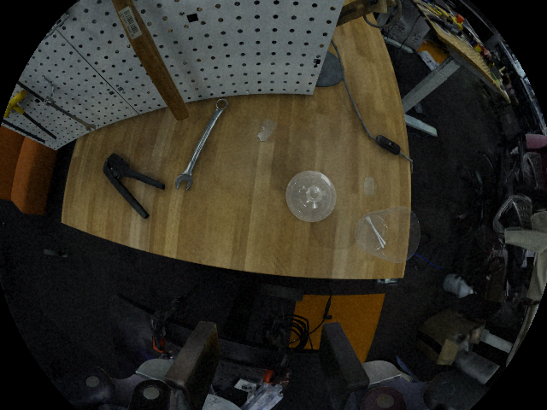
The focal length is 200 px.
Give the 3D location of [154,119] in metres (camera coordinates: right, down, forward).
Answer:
(-0.271, -0.195, 0.359)

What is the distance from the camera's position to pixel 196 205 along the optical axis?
1.130ft

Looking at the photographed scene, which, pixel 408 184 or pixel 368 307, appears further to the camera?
pixel 368 307

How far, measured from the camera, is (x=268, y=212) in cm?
34.8

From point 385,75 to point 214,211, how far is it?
0.558 metres

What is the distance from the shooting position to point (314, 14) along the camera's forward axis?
174mm

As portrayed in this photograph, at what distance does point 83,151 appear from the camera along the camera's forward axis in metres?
0.345

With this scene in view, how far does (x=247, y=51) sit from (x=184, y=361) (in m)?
0.363

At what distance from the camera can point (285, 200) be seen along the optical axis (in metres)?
0.351

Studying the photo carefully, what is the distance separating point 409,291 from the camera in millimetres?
1068

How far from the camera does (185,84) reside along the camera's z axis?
0.304m

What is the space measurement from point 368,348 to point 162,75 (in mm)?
1677

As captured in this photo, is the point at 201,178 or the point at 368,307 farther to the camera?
the point at 368,307

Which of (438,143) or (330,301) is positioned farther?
(438,143)

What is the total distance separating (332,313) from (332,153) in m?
1.056

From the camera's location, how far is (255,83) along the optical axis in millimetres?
333

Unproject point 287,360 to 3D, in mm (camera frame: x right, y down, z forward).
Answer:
(25, 278, 274)
